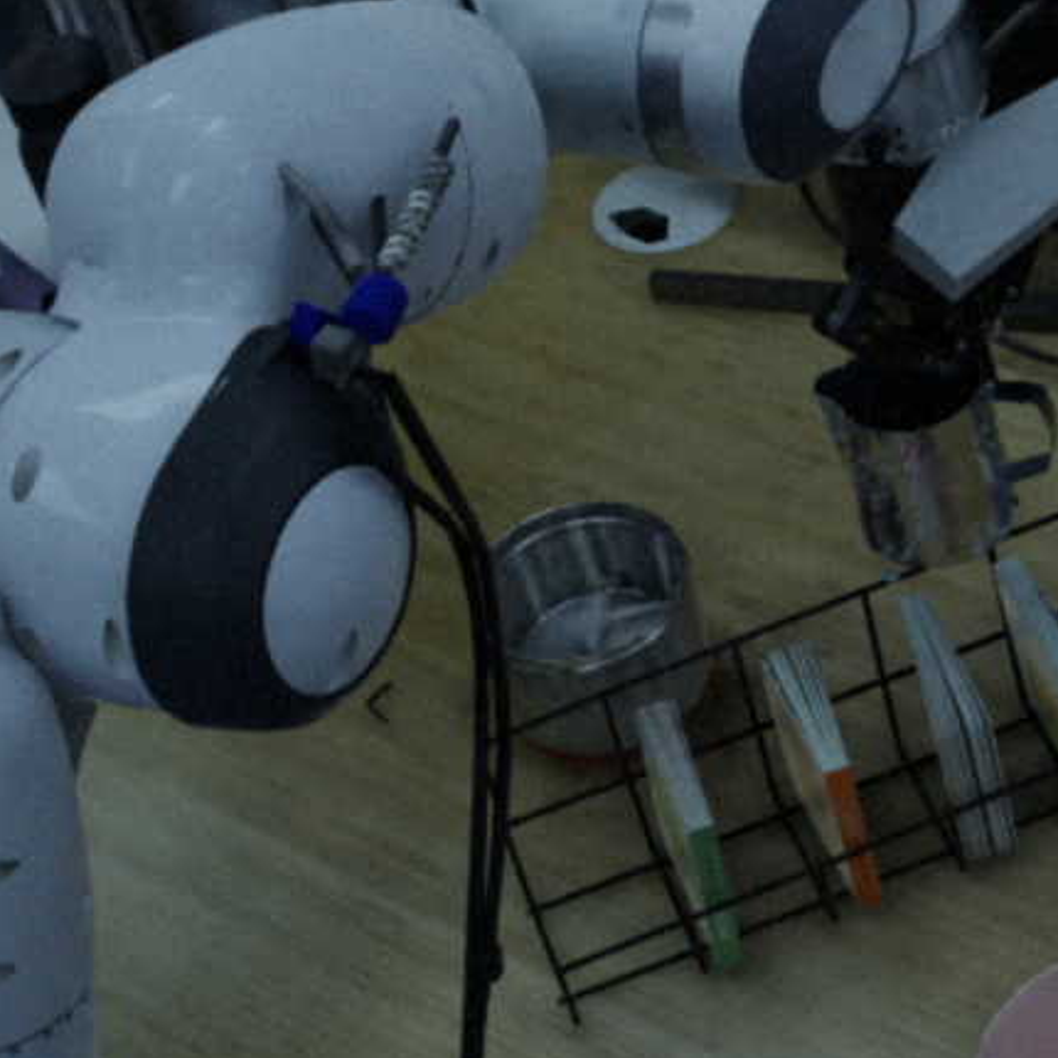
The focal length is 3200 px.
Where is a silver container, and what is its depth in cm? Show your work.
Pixel: (889, 417)
Endpoints: (849, 478), (1055, 411)
Size in pixels = √((1055 - 849)² + (478 - 411)²) = 217 px
Physical size ≈ 9.9 cm
Distance = focal length · physical size / size in pixels = 3200 · 9.9 / 217 = 146.0 cm
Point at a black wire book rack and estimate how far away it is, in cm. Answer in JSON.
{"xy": [687, 926], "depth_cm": 149.9}
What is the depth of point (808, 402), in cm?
181.1
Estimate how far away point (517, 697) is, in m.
1.626
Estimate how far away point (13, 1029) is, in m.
0.912
